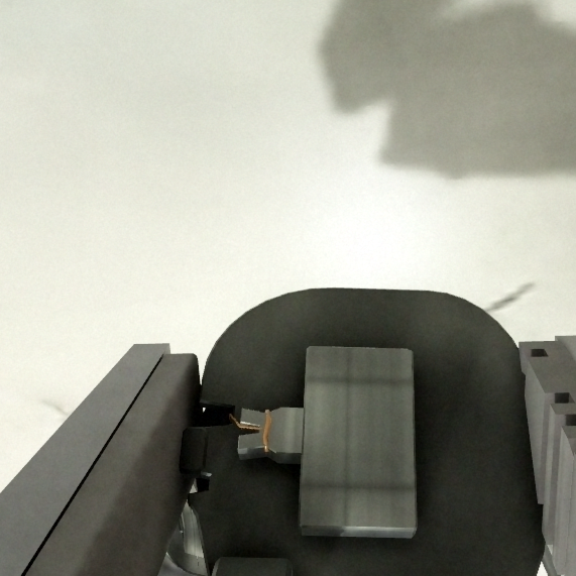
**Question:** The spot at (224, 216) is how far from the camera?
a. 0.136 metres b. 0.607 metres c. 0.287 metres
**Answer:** a

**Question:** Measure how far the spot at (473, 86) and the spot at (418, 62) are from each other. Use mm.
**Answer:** 9 millimetres

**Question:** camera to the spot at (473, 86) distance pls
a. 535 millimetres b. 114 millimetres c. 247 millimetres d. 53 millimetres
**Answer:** b

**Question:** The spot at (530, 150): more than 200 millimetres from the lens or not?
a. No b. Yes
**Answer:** a

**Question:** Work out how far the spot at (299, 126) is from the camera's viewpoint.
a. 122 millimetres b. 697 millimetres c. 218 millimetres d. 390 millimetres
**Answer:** a

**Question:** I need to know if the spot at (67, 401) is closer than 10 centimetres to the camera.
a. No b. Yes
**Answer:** a

